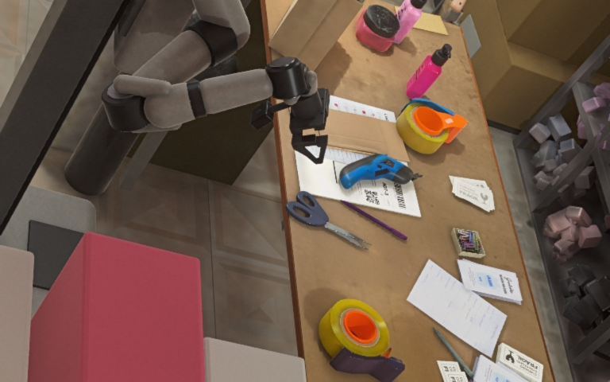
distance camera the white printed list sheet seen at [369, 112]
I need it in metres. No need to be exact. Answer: 3.0 m
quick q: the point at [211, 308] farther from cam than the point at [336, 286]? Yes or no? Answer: yes
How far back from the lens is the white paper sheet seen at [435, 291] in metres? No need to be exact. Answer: 2.8 m
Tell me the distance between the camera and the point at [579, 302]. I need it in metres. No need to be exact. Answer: 4.3 m
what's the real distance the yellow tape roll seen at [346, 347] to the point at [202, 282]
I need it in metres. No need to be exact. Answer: 1.3 m
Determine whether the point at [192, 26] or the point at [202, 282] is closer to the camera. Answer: the point at [192, 26]
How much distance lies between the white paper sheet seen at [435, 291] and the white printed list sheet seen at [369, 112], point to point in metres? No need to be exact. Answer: 0.5 m
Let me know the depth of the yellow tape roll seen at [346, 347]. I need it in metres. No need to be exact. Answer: 2.5 m
